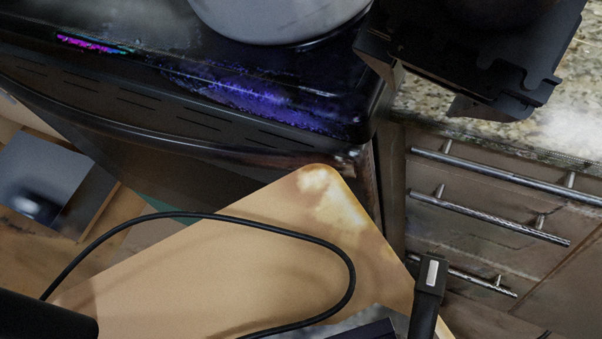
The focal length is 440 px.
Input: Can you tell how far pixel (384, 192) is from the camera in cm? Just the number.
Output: 57.9
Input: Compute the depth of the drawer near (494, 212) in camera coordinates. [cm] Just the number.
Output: 62.4
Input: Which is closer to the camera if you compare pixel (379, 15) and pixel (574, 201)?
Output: pixel (379, 15)
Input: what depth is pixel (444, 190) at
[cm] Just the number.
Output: 63.3
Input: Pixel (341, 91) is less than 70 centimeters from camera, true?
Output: yep
